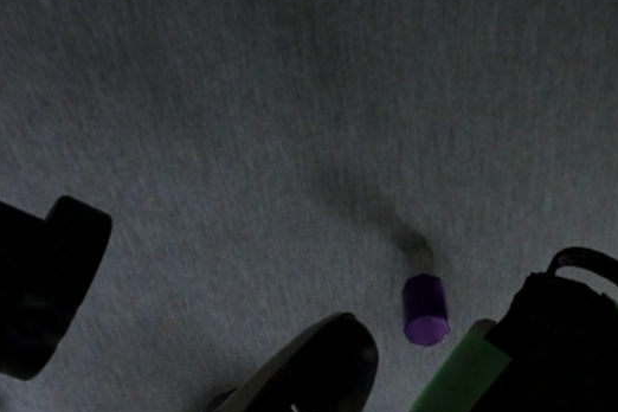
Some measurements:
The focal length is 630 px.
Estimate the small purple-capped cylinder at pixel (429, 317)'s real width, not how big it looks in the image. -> Approx. 1.6 cm.
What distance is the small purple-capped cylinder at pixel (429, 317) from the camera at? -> Approx. 20.8 cm.
